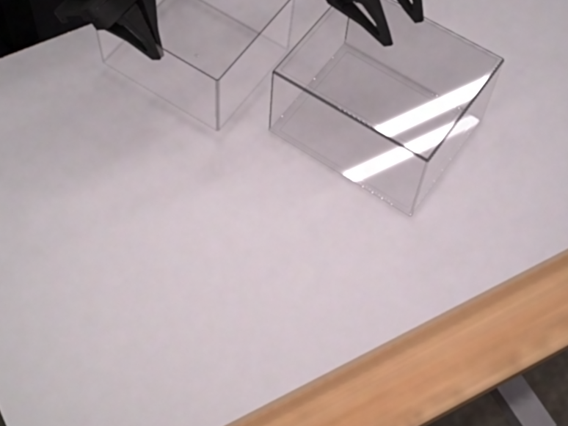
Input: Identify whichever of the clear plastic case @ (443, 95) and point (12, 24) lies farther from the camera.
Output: Point (12, 24)
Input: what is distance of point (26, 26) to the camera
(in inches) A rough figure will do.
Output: ~69 inches
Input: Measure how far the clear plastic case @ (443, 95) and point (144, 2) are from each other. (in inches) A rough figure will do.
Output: ~12 inches
